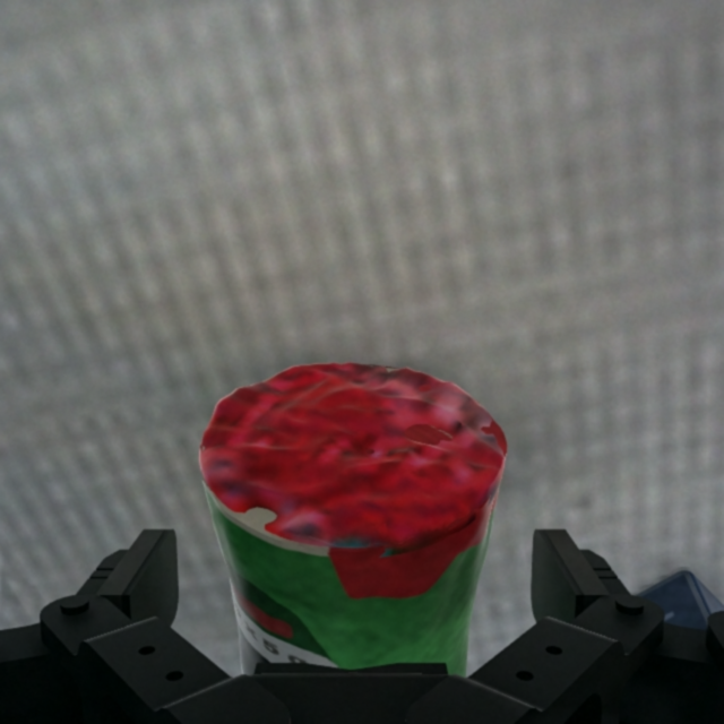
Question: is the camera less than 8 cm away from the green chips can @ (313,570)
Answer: No

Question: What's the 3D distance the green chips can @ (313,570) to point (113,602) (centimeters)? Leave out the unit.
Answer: 3.9

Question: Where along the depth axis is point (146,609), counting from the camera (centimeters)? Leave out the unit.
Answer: 16.0

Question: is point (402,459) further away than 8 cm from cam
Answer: Yes

